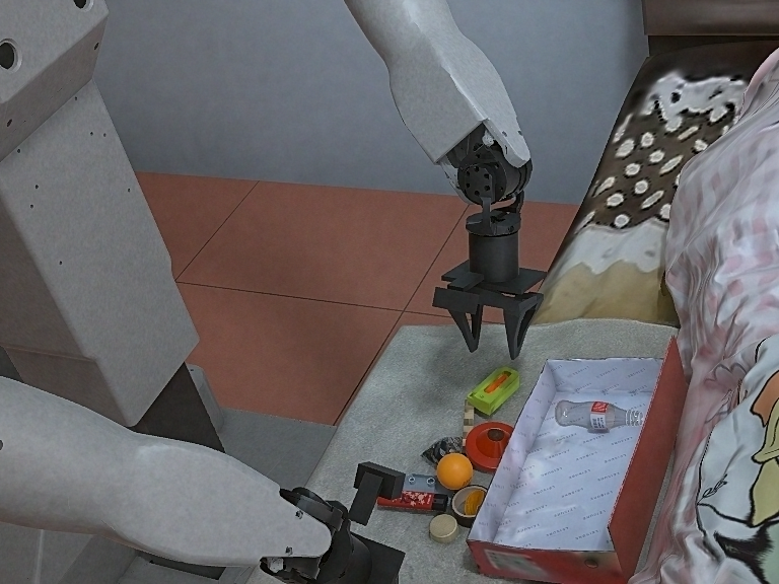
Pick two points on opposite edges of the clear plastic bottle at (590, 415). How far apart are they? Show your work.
True size ≈ 10.2 cm
Edges: (554, 414), (643, 417)
Apparent size = √((643 - 554)² + (417 - 414)²) = 89 px
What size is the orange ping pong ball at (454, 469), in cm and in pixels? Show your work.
True size ≈ 4.0 cm
Edges: (454, 453), (454, 489)
Apparent size = 489 - 453 = 36 px
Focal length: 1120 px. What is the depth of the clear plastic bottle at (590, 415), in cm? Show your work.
Distance from the camera = focal length × true size / apparent size = 1120 × 10.2 / 89 = 128.4 cm
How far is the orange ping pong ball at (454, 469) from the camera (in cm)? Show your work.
Distance from the camera = focal length × true size / apparent size = 1120 × 4.0 / 36 = 124.4 cm
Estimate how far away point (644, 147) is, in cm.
176.1
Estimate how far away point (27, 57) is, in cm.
106.9
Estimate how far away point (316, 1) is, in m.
2.440
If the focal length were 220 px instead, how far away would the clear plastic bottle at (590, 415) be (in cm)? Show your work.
Distance from the camera = focal length × true size / apparent size = 220 × 10.2 / 89 = 25.2 cm
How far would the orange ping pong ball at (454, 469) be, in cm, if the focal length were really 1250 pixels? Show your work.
Distance from the camera = focal length × true size / apparent size = 1250 × 4.0 / 36 = 138.9 cm
